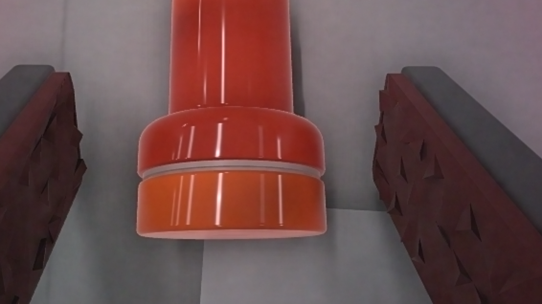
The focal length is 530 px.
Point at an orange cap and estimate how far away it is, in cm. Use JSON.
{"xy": [181, 202], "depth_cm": 6.2}
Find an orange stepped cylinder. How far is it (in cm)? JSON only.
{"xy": [225, 12], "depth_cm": 7.2}
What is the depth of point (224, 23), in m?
0.071
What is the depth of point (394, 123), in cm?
6.7
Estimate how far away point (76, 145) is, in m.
0.070
